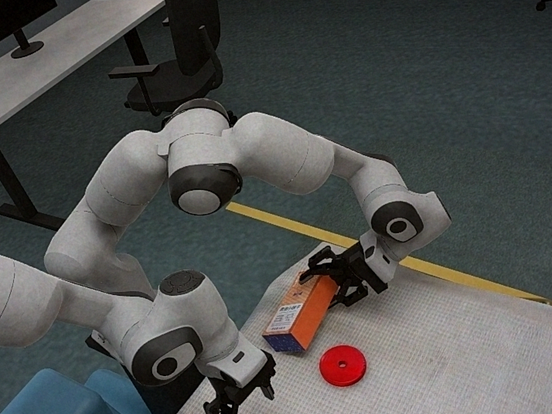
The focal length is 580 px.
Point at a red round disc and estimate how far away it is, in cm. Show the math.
Position in the image: (353, 358)
Endpoints: (319, 366), (366, 366)
Span in the image = 366 − 319 = 47 px
Real span ≈ 9.4 cm
Depth = focal length × real span ÷ span in the image = 580 × 9.4 ÷ 47 = 116.0 cm
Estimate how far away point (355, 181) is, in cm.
116.6
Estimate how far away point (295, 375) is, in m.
1.199
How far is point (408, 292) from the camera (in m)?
1.290
